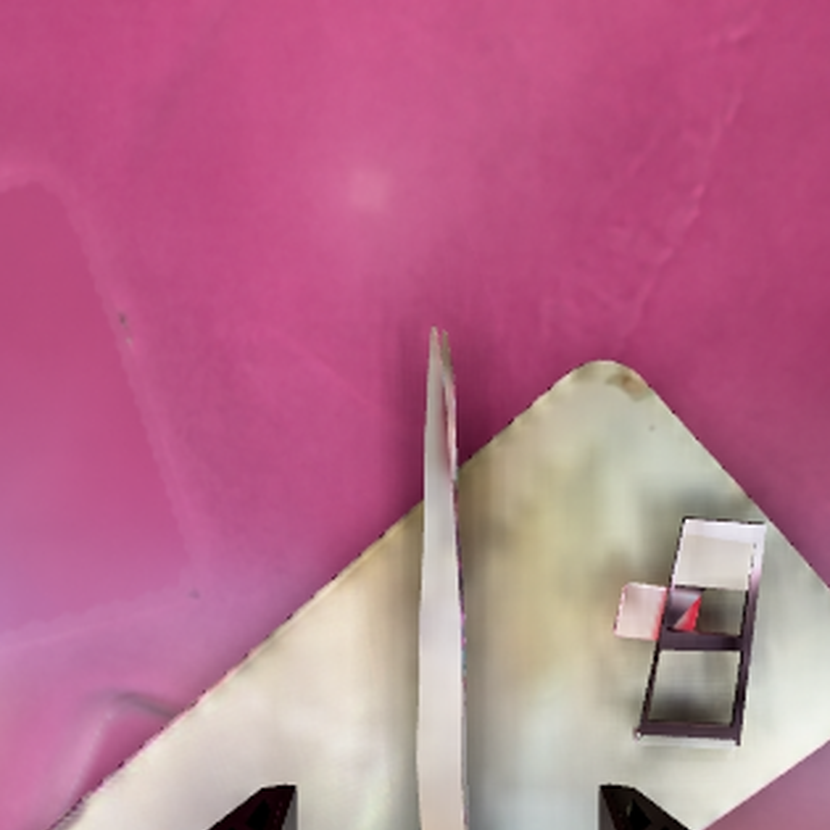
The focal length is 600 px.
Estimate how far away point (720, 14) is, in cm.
8.9
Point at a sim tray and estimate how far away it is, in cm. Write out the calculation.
Position in the image: (736, 559)
Edge pixels: (614, 623), (753, 639)
Size in the image = √((753 - 614)² + (639 - 623)²) = 140 px
Physical size ≈ 2.2 cm
Depth = focal length · physical size / size in the image = 600 · 2.2 / 140 = 9.4 cm
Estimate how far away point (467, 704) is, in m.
0.10
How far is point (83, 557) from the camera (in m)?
0.11
